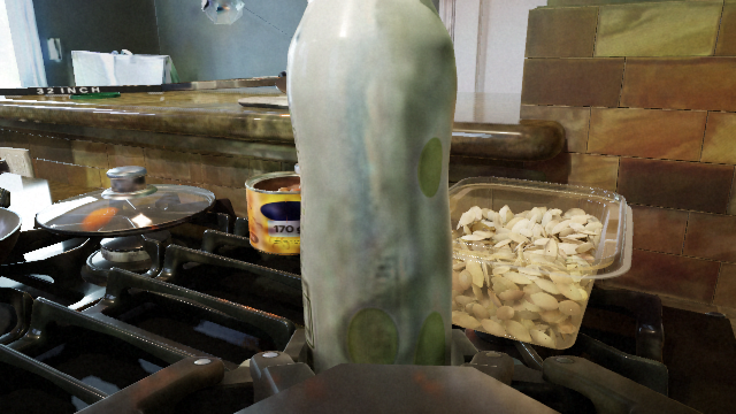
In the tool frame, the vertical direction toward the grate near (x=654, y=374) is down.
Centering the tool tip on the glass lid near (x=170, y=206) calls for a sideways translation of 0.23 metres left.
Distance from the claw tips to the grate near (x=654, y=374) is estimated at 0.21 metres.
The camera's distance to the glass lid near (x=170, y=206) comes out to 0.56 metres.
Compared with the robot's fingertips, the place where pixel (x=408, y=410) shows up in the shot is lower.
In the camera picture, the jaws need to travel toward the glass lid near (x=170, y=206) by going up.
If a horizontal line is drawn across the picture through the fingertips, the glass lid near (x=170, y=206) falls above it.
